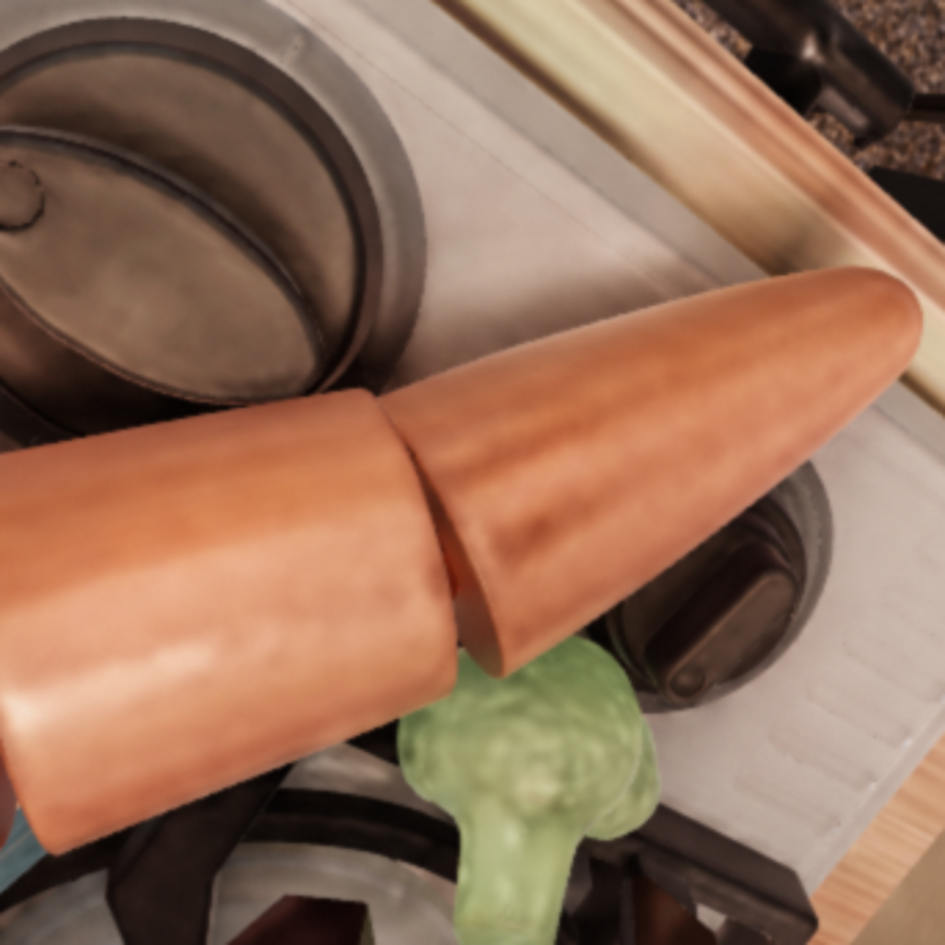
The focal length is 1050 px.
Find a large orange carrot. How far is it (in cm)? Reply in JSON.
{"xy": [238, 613], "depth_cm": 9.0}
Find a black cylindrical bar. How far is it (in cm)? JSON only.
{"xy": [789, 37], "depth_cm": 18.1}
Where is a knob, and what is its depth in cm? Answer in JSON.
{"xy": [61, 205], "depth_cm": 9.6}
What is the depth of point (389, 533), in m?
0.096
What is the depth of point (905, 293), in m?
0.130
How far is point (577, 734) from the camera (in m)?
0.121
